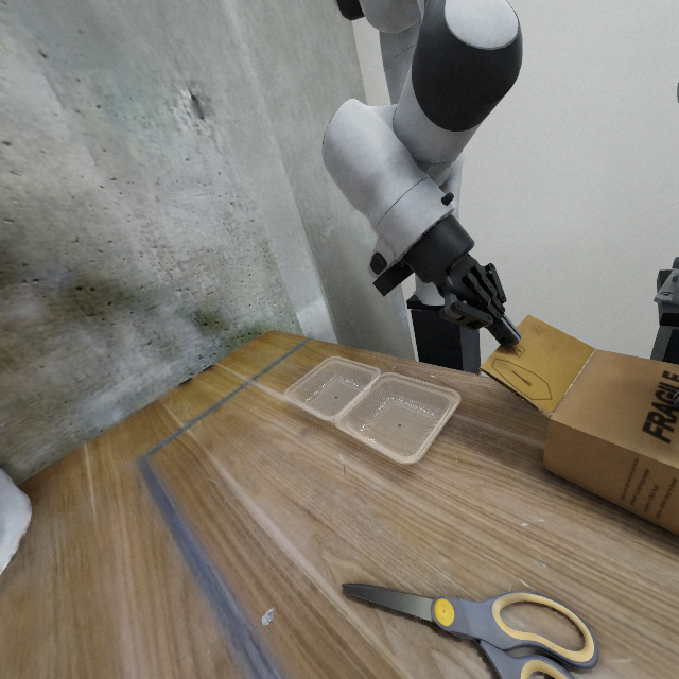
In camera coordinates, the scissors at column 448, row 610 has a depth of 24 cm.
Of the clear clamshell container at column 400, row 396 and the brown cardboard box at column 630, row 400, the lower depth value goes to the brown cardboard box.
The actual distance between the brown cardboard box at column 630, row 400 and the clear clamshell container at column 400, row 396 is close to 29 cm.
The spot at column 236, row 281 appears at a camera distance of 87 cm.
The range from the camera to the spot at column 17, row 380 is 57 cm.
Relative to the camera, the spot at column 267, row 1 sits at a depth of 83 cm.
